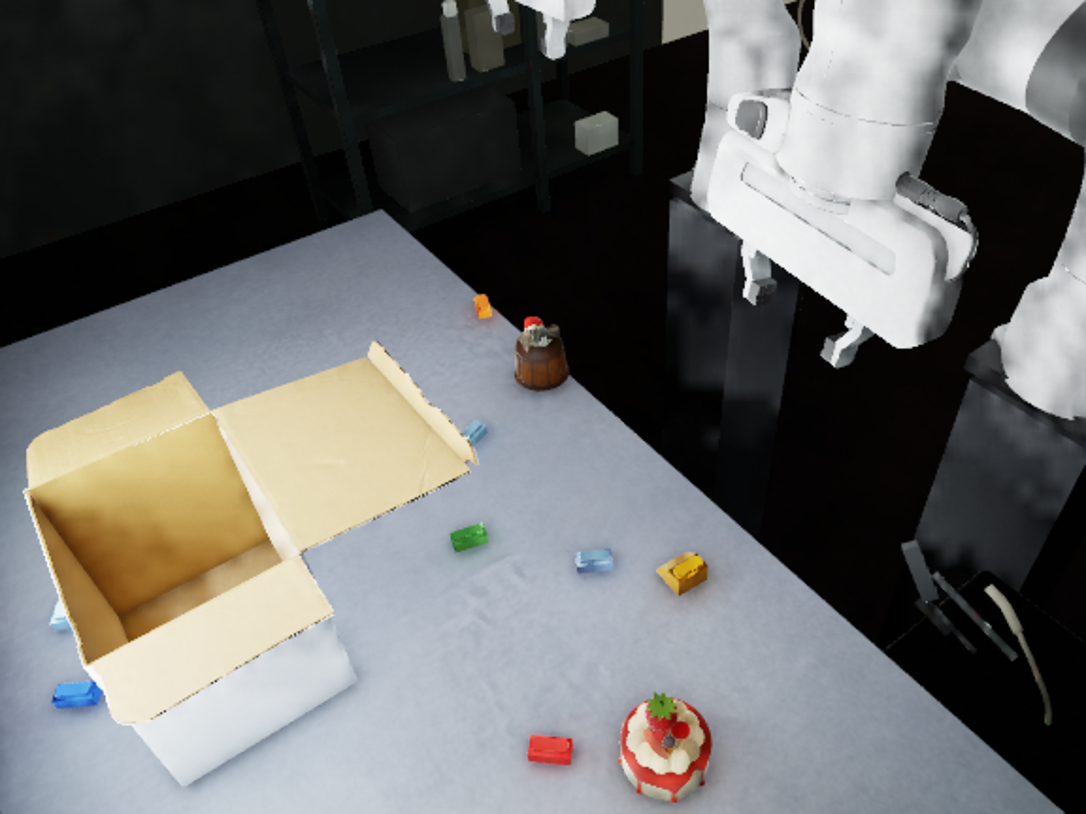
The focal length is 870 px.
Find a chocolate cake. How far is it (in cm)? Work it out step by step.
Location: (536, 353)
Opposite edges: (542, 320), (542, 391)
Size in the image = 391 - 320 = 71 px
Physical size ≈ 7.7 cm
Distance from the camera = focal length * physical size / size in the image = 870 * 7.7 / 71 = 94.4 cm
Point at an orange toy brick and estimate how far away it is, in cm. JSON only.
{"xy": [691, 573], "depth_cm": 73.7}
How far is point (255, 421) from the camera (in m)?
0.68
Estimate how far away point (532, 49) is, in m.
2.33
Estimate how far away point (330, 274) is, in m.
1.12
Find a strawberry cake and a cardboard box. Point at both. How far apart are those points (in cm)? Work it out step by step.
Strawberry cake: pixel (672, 754), depth ≈ 59.7 cm
Cardboard box: pixel (285, 468), depth ≈ 63.8 cm
Offset across the image ≈ 34.2 cm
Depth offset = 63.8 - 59.7 = 4.1 cm
Distance = sqrt(offset across the image^2 + depth offset^2) = sqrt(34.2^2 + 4.1^2) = 34.4 cm
